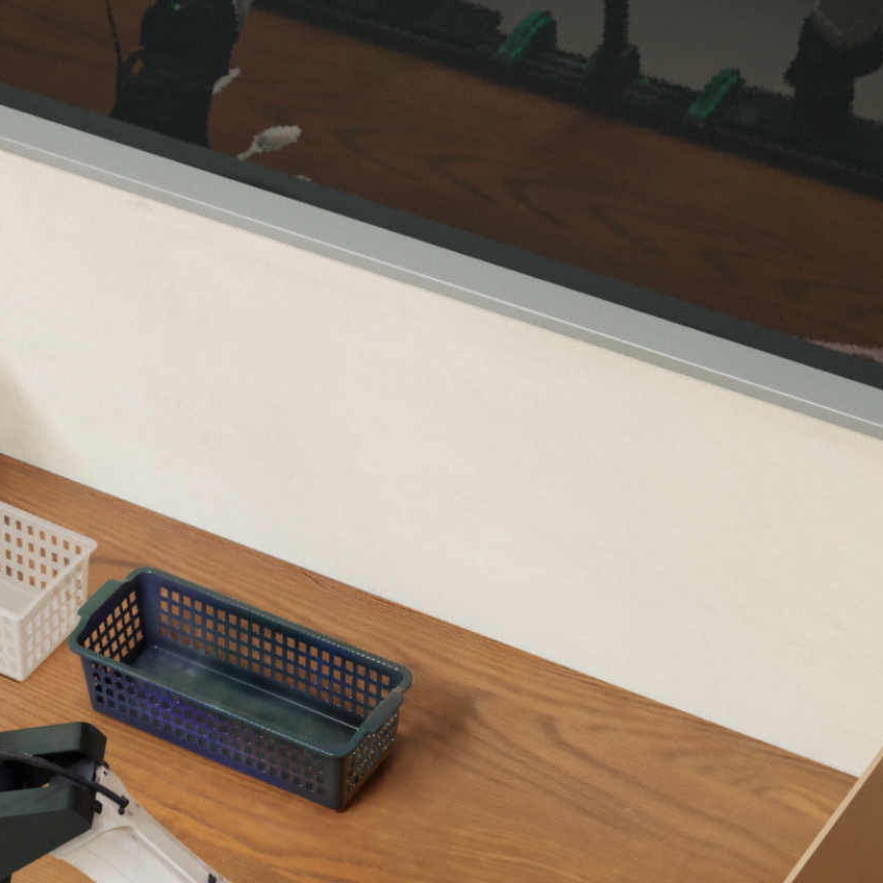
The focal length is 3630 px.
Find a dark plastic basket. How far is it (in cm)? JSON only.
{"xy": [203, 683], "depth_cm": 327.7}
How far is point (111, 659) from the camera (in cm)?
318.0
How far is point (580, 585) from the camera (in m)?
3.215
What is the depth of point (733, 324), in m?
2.984
